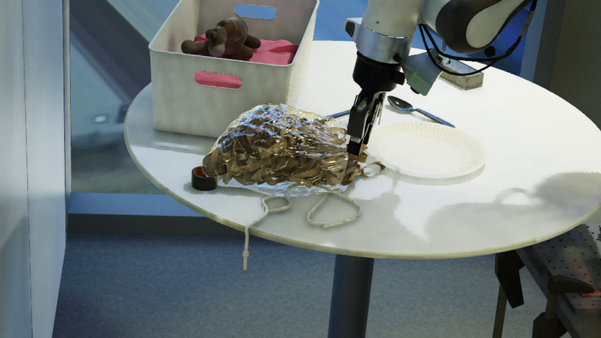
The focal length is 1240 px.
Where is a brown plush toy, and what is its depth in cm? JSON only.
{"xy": [238, 36], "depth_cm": 237.7}
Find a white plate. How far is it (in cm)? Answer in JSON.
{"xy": [428, 155], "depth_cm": 225.7}
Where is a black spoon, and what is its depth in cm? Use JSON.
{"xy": [403, 104], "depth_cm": 244.3}
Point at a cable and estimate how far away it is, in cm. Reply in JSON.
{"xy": [244, 254], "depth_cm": 199.7}
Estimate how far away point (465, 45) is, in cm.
191.8
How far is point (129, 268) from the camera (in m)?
3.927
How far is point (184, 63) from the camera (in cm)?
220.6
